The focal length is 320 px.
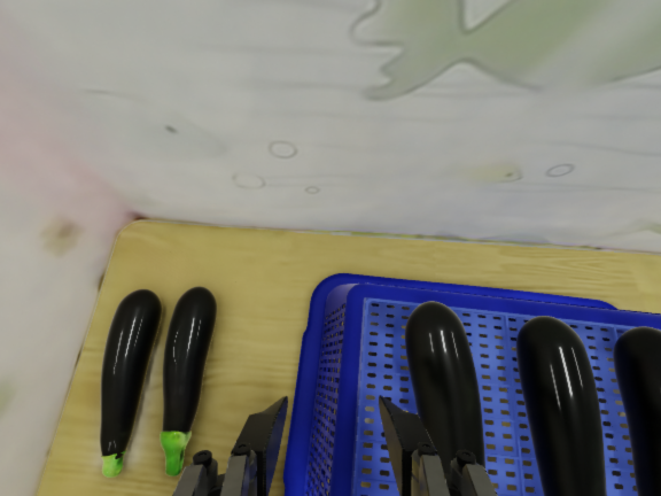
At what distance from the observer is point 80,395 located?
31.2cm

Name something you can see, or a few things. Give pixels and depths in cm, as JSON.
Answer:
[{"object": "dark purple eggplant", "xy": [544, 373], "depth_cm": 19.8}]

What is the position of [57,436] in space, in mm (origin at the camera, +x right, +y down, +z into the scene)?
(-256, 179, 299)

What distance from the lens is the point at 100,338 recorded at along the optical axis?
33.2cm

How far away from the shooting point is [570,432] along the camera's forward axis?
184 millimetres

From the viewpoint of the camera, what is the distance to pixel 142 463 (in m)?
0.293

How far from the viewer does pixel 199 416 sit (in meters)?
0.308

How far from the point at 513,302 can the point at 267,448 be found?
0.715 feet

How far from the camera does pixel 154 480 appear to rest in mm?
289

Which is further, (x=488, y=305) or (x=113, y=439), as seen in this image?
(x=113, y=439)

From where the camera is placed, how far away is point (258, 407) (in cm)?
31.2

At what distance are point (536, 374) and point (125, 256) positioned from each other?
40.7 centimetres

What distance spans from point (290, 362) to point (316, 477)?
10.5cm

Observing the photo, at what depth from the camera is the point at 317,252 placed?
373 mm

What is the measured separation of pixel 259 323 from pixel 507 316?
23.6 centimetres

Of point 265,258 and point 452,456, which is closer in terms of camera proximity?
point 452,456

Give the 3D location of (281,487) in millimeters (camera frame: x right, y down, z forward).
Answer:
(-45, 219, 289)

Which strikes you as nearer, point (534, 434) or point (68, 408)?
point (534, 434)
